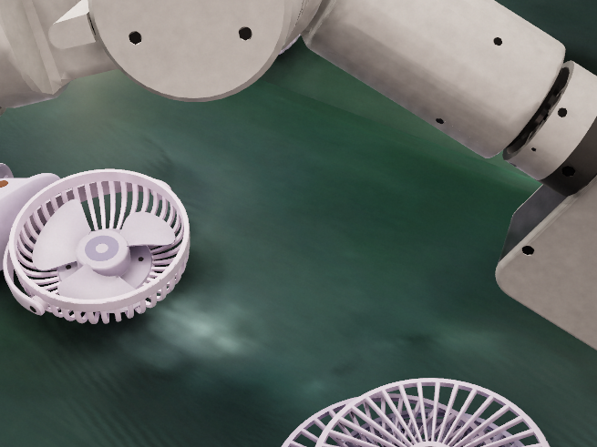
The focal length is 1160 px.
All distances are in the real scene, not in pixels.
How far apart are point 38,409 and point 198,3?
0.541 meters

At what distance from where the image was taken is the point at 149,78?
372mm

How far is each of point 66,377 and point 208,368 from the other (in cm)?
10.8

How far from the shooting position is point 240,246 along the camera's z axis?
3.101 ft

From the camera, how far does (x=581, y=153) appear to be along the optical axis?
18.10 inches

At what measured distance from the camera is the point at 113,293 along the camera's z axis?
0.879m

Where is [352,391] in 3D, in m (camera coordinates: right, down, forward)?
(0.037, 0.117, 0.819)

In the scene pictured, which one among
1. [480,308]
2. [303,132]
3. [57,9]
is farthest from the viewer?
[303,132]

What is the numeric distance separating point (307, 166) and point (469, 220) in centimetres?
15.6

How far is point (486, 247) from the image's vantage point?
913mm

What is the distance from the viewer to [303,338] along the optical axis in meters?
0.861

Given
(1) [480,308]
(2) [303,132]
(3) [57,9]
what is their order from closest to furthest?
(3) [57,9]
(1) [480,308]
(2) [303,132]

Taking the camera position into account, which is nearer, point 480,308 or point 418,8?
point 418,8

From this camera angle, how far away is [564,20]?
1.157 m

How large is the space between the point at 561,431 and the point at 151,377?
28.8cm

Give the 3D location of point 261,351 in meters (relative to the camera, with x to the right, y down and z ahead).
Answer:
(-0.028, 0.094, 0.855)

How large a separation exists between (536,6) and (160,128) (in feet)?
1.304

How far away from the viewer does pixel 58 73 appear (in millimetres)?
434

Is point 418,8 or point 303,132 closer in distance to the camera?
point 418,8

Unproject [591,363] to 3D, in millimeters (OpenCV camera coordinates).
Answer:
(199, 96, 815)

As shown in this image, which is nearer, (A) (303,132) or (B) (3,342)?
(B) (3,342)

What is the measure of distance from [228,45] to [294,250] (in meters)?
0.576

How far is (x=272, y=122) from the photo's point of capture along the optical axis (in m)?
1.068
